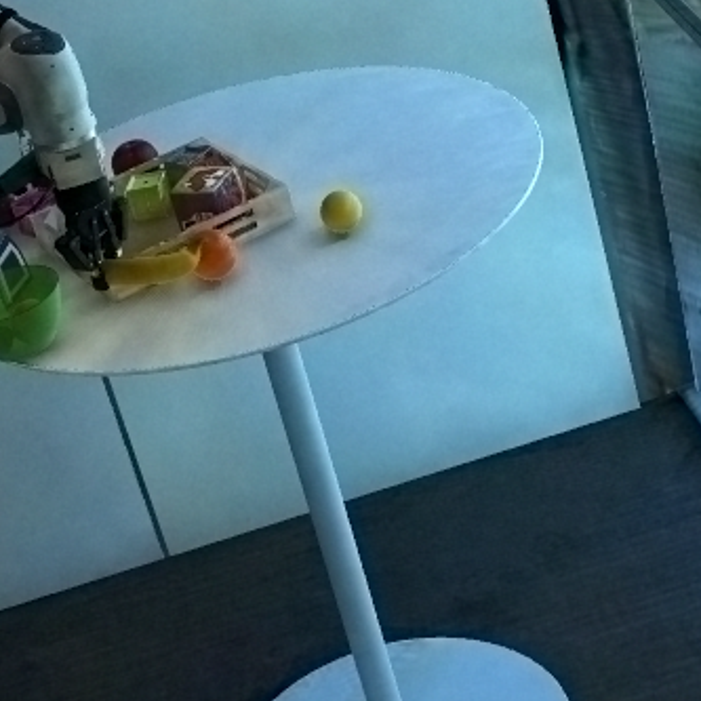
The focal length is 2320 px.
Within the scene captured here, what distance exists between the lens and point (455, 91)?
11.797 ft

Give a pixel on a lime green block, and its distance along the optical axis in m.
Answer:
(146, 192), 3.426 m

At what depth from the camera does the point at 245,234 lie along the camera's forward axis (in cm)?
331.0

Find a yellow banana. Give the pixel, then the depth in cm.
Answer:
(137, 268), 307.3 cm

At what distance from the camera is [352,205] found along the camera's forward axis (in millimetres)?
3246

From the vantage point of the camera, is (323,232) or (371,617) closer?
(323,232)

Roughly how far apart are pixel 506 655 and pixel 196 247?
130.2 centimetres

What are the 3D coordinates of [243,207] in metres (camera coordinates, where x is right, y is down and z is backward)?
(-0.152, -0.203, -3.293)

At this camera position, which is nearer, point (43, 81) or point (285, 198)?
point (43, 81)

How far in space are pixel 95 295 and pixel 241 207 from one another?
0.792 ft

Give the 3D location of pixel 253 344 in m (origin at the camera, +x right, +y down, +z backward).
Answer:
(-0.127, -0.008, -3.047)

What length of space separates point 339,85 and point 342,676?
1093 mm

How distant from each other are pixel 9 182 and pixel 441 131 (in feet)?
2.458

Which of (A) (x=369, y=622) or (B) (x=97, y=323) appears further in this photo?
(A) (x=369, y=622)

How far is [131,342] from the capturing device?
3135mm

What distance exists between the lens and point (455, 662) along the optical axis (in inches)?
161.96

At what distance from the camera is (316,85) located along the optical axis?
3.752 m

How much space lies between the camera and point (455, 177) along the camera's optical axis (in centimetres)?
333.2

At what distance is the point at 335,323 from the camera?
3043 millimetres
